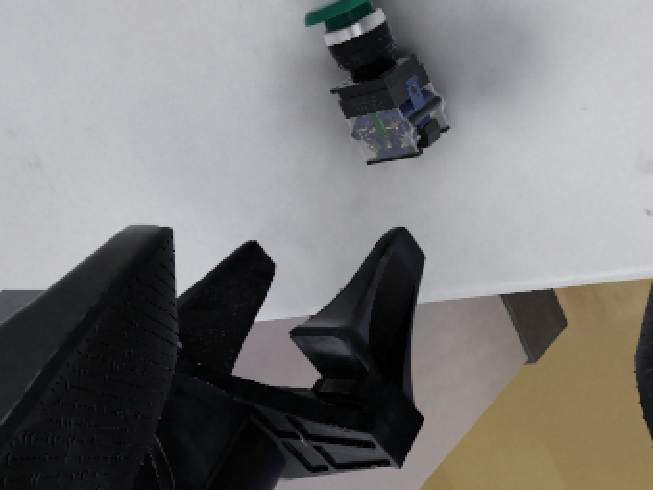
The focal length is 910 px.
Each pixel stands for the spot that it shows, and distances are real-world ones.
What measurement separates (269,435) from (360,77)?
0.166 metres

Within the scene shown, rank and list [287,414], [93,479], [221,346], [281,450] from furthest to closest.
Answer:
[221,346], [281,450], [287,414], [93,479]

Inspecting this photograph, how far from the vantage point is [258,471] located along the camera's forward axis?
32.1 cm

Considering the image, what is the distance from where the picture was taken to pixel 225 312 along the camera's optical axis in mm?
405

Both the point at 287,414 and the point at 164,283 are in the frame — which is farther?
the point at 287,414

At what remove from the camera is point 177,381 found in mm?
317

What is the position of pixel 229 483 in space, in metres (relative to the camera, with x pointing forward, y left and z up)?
(0.313, 0.032, -0.079)

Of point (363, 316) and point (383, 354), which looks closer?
point (363, 316)

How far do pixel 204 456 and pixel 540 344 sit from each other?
1.086 m

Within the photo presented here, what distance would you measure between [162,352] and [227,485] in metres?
0.201

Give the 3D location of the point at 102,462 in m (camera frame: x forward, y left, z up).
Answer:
(0.105, 0.024, -0.024)

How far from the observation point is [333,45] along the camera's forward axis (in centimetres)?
40.0

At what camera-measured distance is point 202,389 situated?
314mm

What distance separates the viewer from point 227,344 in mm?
406

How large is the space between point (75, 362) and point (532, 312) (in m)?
1.280

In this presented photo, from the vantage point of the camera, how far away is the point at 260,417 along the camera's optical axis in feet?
1.045

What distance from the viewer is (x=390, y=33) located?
0.403 m

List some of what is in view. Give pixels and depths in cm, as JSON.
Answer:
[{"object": "green button", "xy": [400, 114], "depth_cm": 39.8}]
